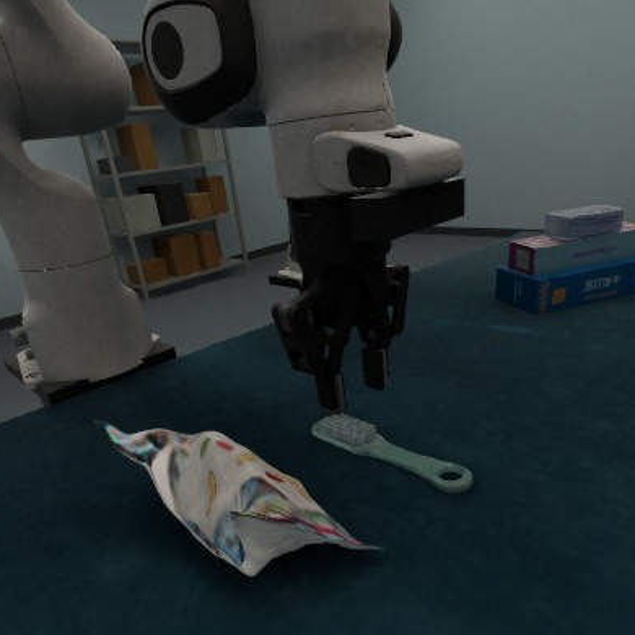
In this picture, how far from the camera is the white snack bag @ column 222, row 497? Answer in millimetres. Around 310 mm
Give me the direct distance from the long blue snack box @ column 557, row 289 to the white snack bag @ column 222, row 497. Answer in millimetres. Around 572 mm
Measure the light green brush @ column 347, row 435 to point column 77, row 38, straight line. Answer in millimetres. Around 506 mm
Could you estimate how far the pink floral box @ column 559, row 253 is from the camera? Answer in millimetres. Around 713 mm
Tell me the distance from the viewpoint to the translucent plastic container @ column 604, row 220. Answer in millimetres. Around 713 mm
